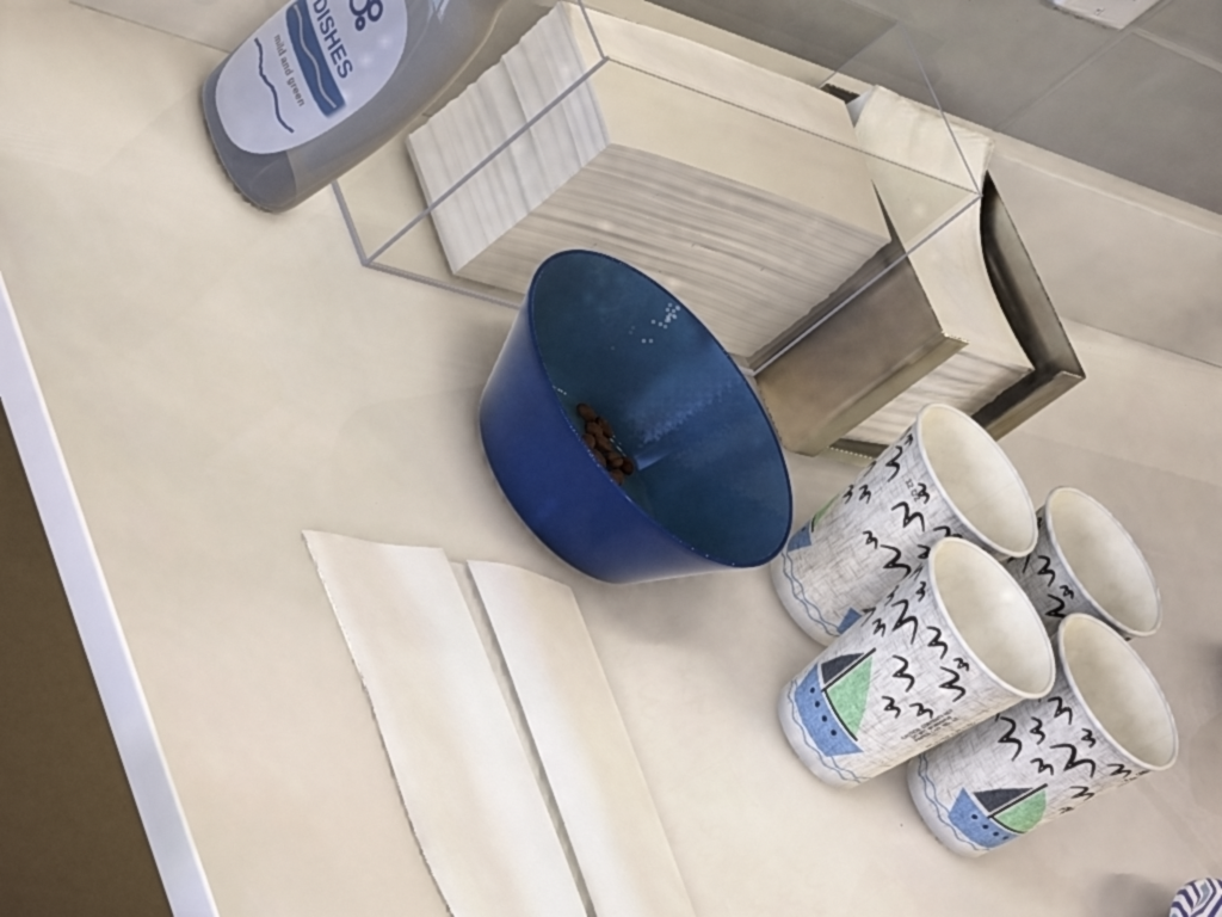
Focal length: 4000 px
* **the paper cup at <986, 656> longest visible dimension (m):** 0.13
* **the napkin holder at <838, 368> camera depth (m):** 2.07
* **the paper cup at <986, 656> breadth (m):** 0.07
* **3D dist the white napkin at <538, 773> to the napkin holder at <838, 368> (m):** 0.41
* **Distance (the blue bowl at <714, 522>, the paper cup at <986, 656>) (m):** 0.15
